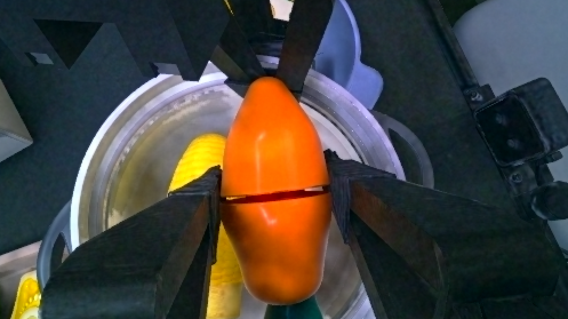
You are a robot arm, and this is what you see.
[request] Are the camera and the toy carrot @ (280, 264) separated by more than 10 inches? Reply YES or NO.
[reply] NO.
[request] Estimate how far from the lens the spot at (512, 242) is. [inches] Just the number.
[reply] 3.1
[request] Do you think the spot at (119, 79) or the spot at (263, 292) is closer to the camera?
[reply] spot at (263, 292)
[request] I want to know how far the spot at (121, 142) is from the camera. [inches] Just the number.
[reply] 6.5
